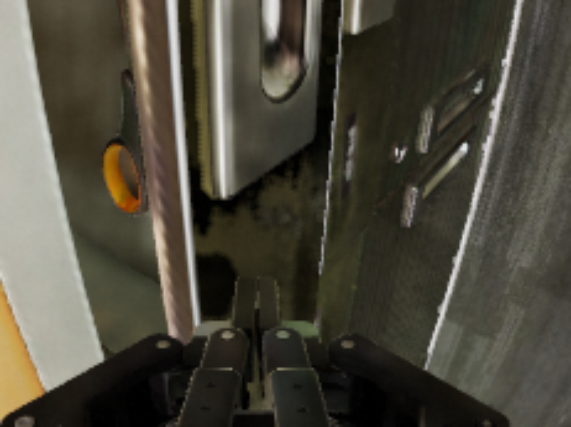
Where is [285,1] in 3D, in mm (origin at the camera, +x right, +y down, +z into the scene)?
(0, -68, 173)

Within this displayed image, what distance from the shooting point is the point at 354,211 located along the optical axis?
0.43 meters

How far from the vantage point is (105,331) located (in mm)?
321

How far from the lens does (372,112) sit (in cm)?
39.1

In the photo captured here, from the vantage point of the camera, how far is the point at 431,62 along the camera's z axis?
486mm

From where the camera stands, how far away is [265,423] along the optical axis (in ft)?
0.43

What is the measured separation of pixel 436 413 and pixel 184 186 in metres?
0.09

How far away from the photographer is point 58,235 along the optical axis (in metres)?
0.20

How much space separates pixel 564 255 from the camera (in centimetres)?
102.9

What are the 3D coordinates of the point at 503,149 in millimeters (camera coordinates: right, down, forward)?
(409, -123, 1015)

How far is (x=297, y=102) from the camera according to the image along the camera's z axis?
0.18m

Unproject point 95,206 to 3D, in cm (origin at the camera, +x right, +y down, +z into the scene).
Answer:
(-12.5, -0.6, 36.0)

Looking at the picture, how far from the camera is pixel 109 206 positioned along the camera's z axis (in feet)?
1.14
